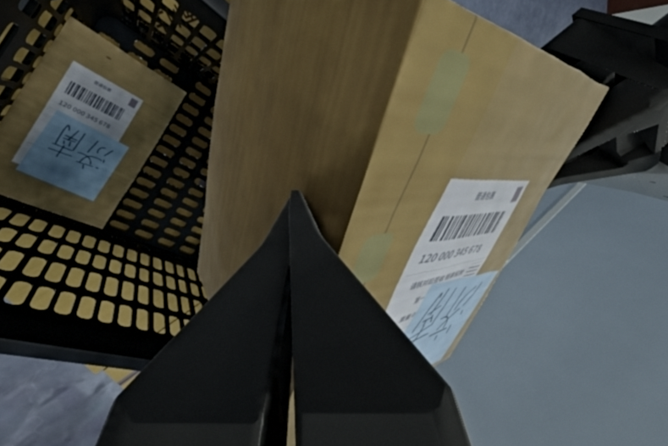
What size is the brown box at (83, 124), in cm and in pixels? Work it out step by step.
Real size ≈ 20.0 cm
Endpoints: (31, 205), (129, 55)
Size in pixels = √((129 - 31)² + (205 - 55)²) = 179 px
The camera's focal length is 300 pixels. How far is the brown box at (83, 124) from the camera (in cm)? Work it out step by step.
Depth = focal length × real size / size in pixels = 300 × 20.0 / 179 = 33.5 cm
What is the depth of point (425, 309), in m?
0.150
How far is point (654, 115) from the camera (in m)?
0.140
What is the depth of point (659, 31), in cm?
14.6
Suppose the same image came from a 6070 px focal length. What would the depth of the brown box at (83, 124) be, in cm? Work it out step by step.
Depth = focal length × real size / size in pixels = 6070 × 20.0 / 179 = 678.2 cm
